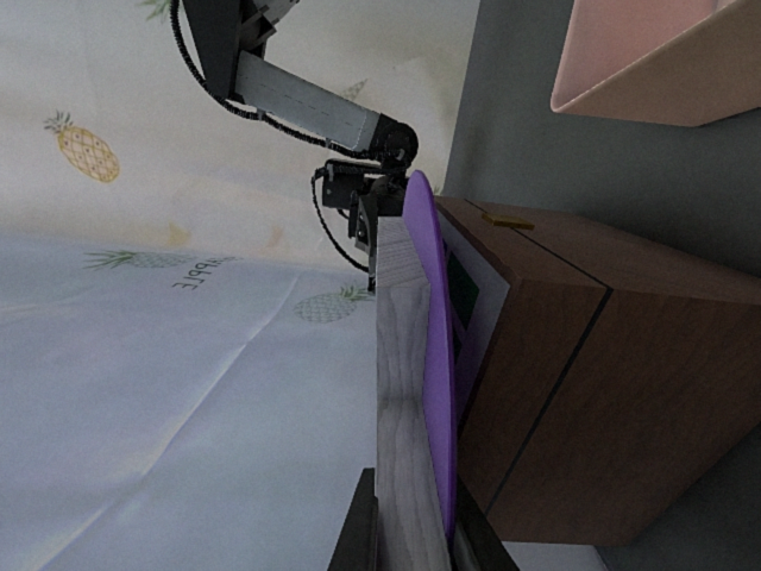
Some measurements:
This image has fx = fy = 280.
<question>What do the fingertips have to move, sideways, up/down and forward/back, to reach point (x=649, y=243)? Use centimetres.</question>
<answer>12.5 cm right, 6.2 cm up and 7.4 cm forward</answer>
<question>How far is it, along the gripper's heading, from the fingertips to point (x=478, y=271)? Use centimetres.</question>
<answer>Approx. 3.6 cm</answer>
<question>How far to the side of the end effector does point (x=478, y=271) lie? Use centimetres.</question>
<answer>2.8 cm right</answer>
<question>Tell me whether the hand should shift up or down, as the wrist camera sees it, to point at point (x=727, y=340).</question>
<answer>Up</answer>
<question>Say whether point (x=727, y=340) is left of the gripper. (yes/no)</question>
<answer>No</answer>
